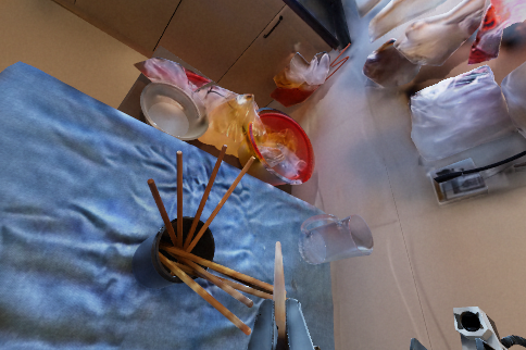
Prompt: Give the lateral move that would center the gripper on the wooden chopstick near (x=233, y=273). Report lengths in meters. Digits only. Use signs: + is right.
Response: -0.054

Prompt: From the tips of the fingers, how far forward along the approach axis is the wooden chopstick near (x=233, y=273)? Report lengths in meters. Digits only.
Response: 0.145

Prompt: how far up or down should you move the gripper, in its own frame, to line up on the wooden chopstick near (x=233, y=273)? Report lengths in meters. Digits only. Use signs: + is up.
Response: -0.165

